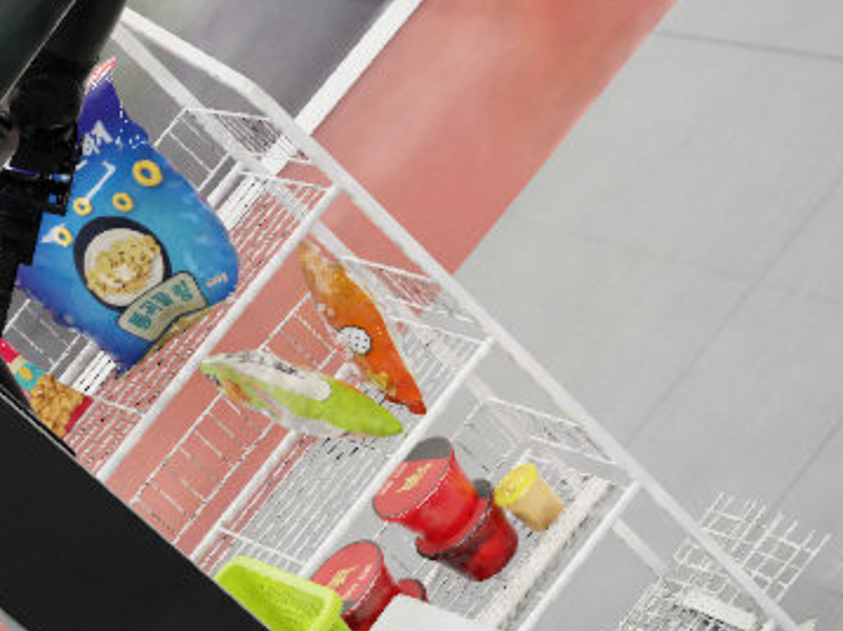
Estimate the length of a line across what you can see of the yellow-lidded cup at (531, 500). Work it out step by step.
Actual size: about 7.9 cm
Opposite edges: (506, 475), (553, 522)
Size in pixels = sqrt((553 - 506)^2 + (522 - 475)^2) = 66 px
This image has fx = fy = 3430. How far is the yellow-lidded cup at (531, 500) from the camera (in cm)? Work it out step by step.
Distance = focal length * actual size / size in pixels = 3430 * 7.9 / 66 = 410.6 cm
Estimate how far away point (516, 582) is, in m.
4.05
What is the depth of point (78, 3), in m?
3.28
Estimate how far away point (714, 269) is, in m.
4.99
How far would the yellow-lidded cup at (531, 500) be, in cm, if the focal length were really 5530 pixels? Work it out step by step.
Distance = focal length * actual size / size in pixels = 5530 * 7.9 / 66 = 661.9 cm
